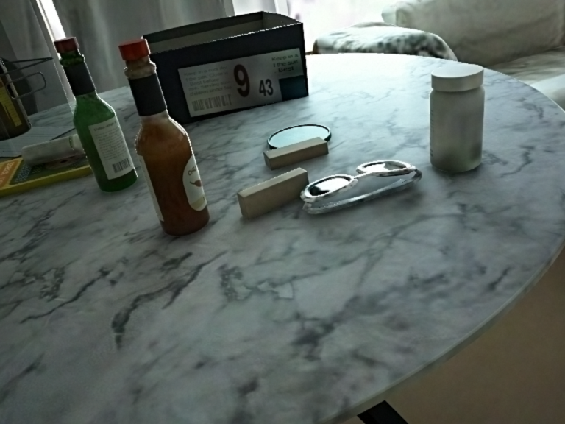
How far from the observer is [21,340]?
13.91 inches

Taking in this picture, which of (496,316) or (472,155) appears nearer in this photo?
(496,316)

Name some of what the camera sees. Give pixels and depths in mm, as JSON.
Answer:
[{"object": "white tube", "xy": [40, 155], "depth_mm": 658}, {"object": "green bottle", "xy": [115, 165], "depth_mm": 554}, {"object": "wooden block", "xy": [274, 194], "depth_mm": 458}, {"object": "brown sauce bottle", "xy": [169, 157], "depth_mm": 409}, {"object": "white bottle", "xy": [448, 152], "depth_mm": 457}]

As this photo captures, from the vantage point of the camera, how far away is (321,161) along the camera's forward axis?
21.51 inches

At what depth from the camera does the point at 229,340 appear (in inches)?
12.46

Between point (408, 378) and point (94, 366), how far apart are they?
0.206 m

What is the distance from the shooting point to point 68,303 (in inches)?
15.14

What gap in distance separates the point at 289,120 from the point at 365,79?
0.208 metres

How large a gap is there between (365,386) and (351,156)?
1.068 feet

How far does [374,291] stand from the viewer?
13.19 inches

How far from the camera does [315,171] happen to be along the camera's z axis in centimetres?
52.4

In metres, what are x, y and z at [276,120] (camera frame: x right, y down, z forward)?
(-0.008, -0.138, 0.704)

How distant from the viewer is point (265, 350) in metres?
0.303

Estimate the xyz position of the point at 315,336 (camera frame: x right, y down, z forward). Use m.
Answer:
(0.022, 0.082, 0.307)

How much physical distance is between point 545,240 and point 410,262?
0.337ft

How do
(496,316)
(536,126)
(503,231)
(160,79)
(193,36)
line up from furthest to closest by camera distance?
(193,36)
(160,79)
(536,126)
(503,231)
(496,316)

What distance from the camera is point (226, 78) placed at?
29.24 inches

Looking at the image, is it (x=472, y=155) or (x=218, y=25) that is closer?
(x=472, y=155)
